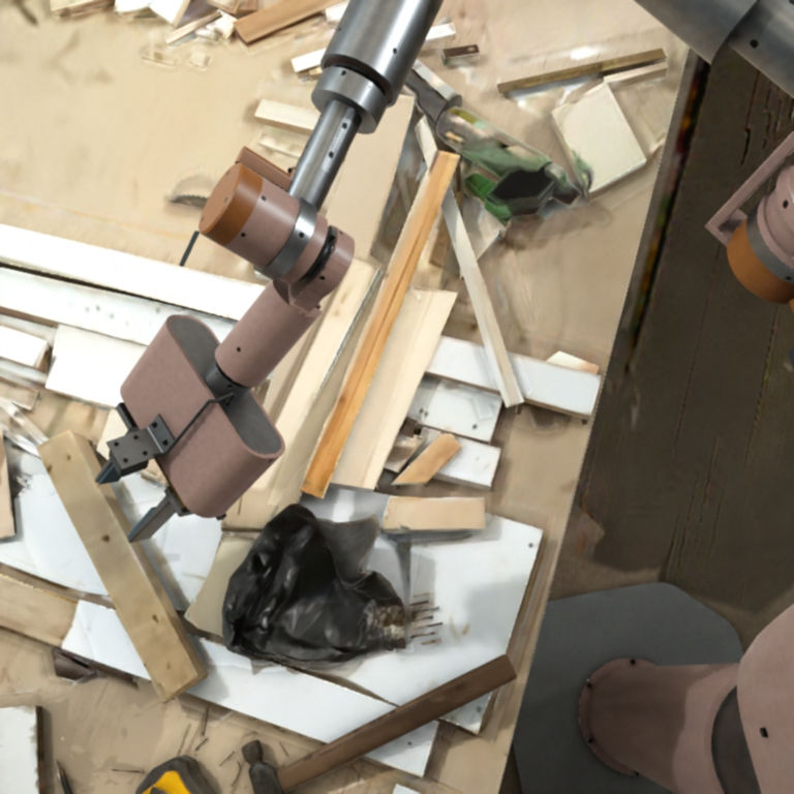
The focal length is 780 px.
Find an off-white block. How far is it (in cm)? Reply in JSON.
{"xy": [603, 126], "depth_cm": 110.2}
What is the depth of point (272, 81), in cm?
121.6
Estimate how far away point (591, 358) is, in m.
1.02
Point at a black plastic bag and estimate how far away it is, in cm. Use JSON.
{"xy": [281, 579], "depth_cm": 87.3}
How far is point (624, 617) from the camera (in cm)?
157.2
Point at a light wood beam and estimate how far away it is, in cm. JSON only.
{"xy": [132, 599], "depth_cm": 90.2}
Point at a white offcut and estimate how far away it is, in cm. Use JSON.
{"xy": [477, 467], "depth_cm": 96.1}
